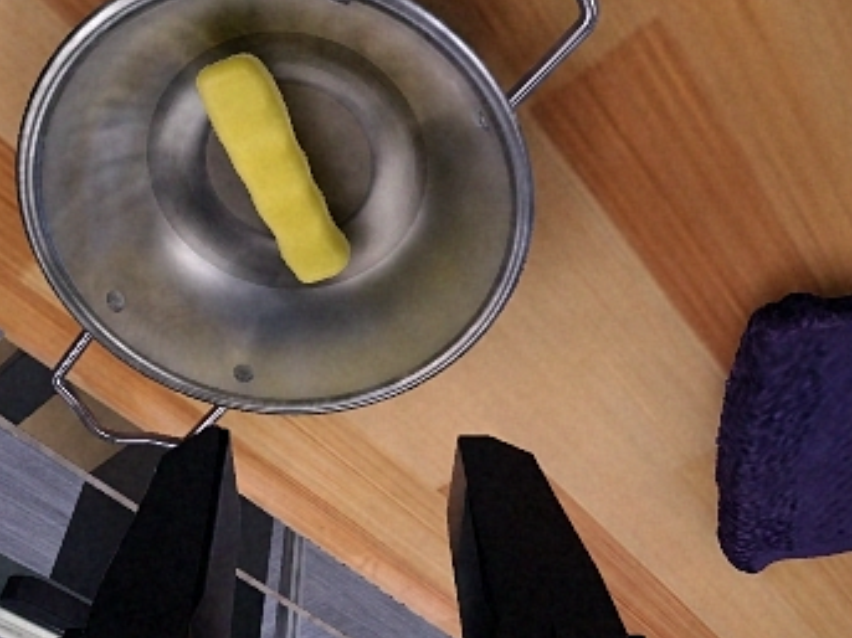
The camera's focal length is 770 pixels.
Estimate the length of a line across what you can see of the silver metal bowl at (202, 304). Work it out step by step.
Real span ≈ 9.7 cm
Edges: (24, 233), (521, 126)
Apparent span = √((521 − 24)² + (233 − 126)²) = 508 px
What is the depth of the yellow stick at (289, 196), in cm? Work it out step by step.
Real span ≈ 5.2 cm
Edges: (221, 59), (330, 276)
Apparent span = √((330 − 221)² + (276 − 59)²) = 243 px
Depth = focal length × real span / apparent span = 770 × 5.2 / 243 = 16.5 cm
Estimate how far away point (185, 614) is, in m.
0.098
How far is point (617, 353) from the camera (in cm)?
21.0
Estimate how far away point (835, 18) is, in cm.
15.3
